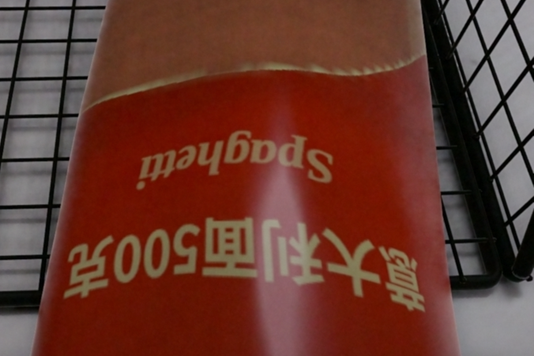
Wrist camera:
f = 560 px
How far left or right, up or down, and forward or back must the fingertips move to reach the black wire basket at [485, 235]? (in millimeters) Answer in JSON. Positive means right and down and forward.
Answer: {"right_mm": 55, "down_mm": -5, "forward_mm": 31}
